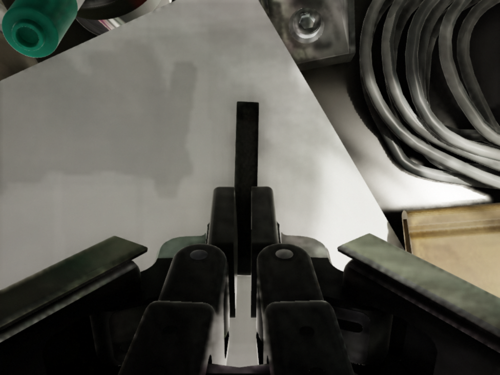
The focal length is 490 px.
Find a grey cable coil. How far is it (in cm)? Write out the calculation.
Pixel: (416, 135)
Edge pixels: (364, 94), (483, 94)
Span in the image = 483 - 364 = 119 px
Physical span ≈ 5.2 cm
Distance from the camera = focal length * physical span / span in the image = 490 * 5.2 / 119 = 21.4 cm
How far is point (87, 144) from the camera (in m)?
0.191
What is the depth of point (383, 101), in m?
0.224
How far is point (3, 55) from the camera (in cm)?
95.7
